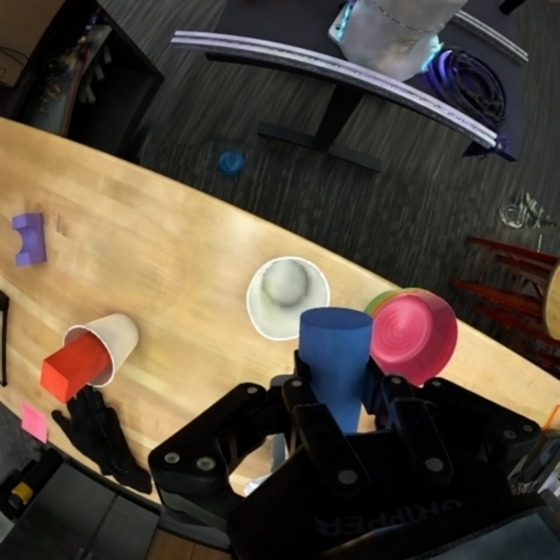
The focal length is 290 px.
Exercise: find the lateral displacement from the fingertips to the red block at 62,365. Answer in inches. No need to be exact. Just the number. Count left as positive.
10

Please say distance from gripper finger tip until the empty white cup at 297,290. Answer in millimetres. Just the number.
191

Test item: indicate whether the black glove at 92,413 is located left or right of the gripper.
left

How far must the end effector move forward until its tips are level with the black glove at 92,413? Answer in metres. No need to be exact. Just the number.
0.18

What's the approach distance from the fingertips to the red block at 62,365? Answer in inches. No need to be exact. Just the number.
2

